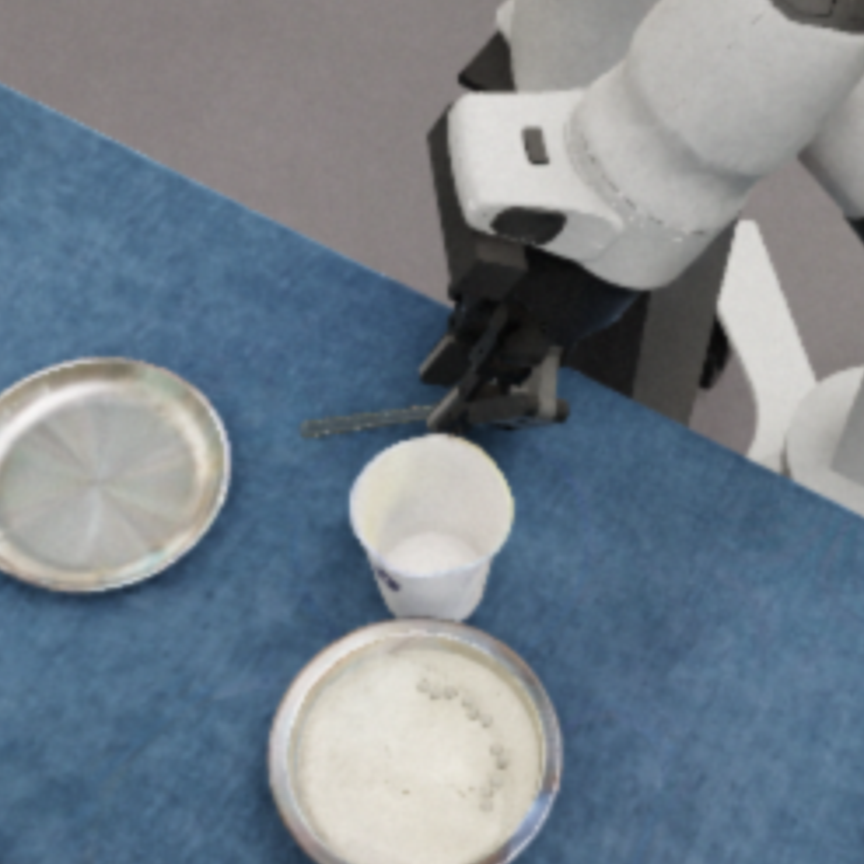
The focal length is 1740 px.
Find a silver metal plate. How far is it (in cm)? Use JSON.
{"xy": [155, 463], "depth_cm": 91.9}
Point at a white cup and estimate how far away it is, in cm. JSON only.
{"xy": [428, 533], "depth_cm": 90.6}
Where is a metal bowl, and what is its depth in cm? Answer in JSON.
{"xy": [334, 669], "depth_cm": 83.3}
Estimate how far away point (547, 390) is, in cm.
84.2
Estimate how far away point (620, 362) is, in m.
1.196
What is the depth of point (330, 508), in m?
0.915
